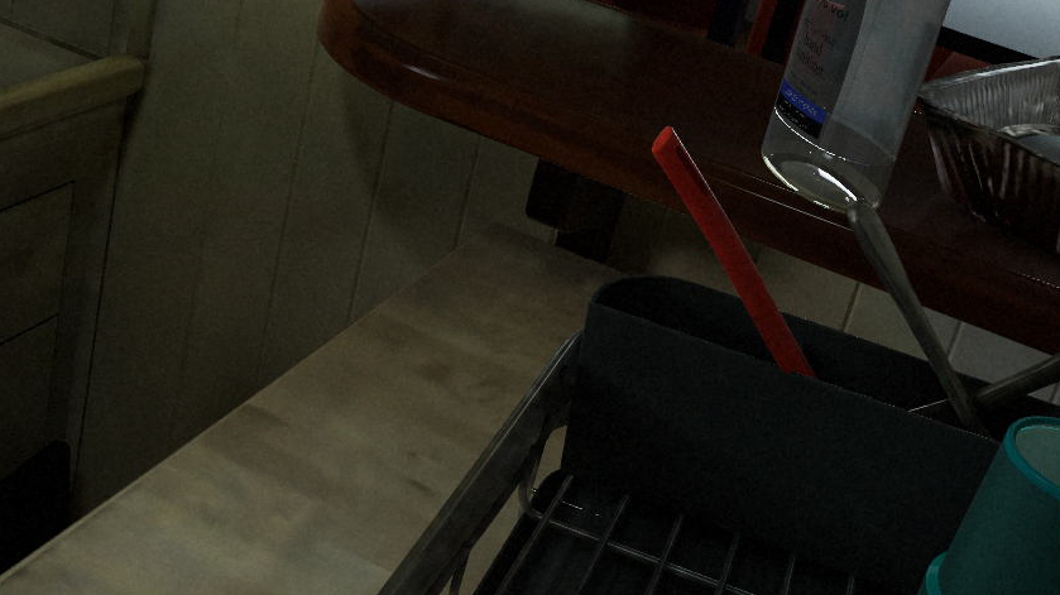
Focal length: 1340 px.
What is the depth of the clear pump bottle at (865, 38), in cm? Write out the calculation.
True size ≈ 8.8 cm
Endpoints: (801, 17), (930, 60)
Size in pixels = √((930 − 801)² + (60 − 17)²) = 136 px
Depth = focal length × true size ÷ size in pixels = 1340 × 8.8 ÷ 136 = 86.7 cm
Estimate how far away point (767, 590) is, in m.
0.668
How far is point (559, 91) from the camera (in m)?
0.920
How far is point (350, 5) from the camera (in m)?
0.974
